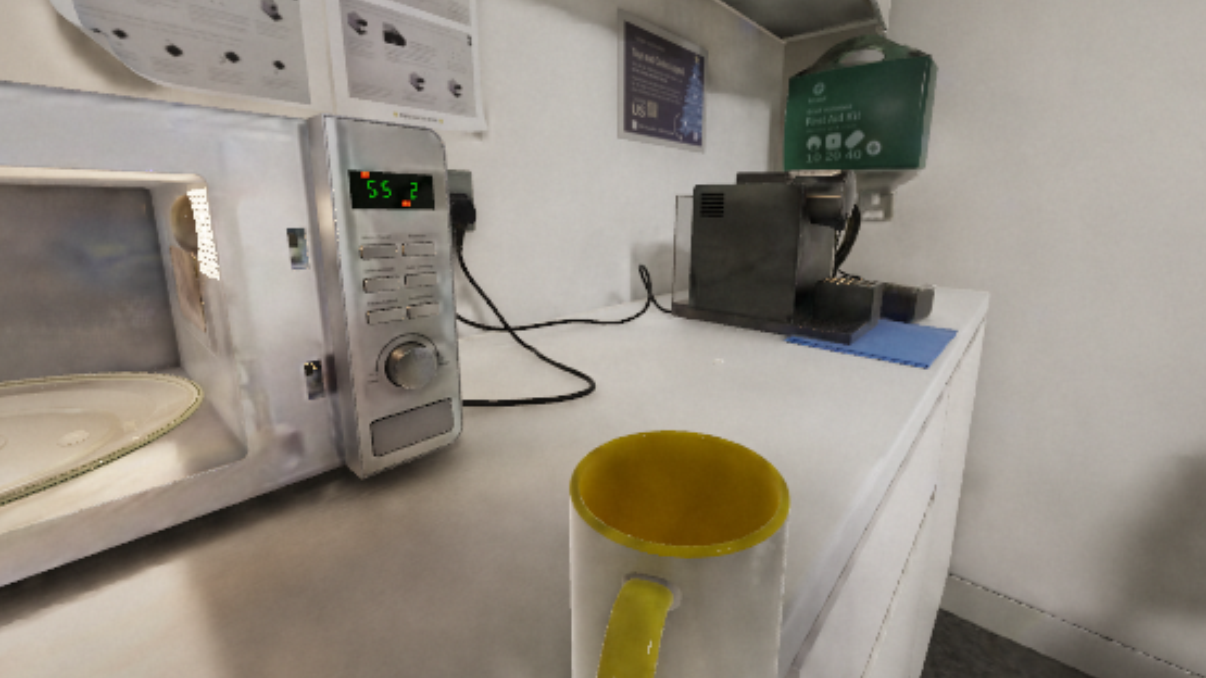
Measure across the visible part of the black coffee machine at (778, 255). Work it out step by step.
Real size ≈ 26.0 cm
Endpoints: (776, 334), (781, 172)
Apparent size = √((781 - 776)² + (334 - 172)²) = 162 px
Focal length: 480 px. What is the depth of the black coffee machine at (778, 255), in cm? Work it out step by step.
Distance = focal length · real size / apparent size = 480 · 26.0 / 162 = 77.0 cm
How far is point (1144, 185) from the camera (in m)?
1.00
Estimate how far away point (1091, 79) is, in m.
1.03
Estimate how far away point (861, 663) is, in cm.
43.0
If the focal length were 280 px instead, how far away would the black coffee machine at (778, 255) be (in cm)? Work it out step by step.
Distance = focal length · real size / apparent size = 280 · 26.0 / 162 = 44.9 cm
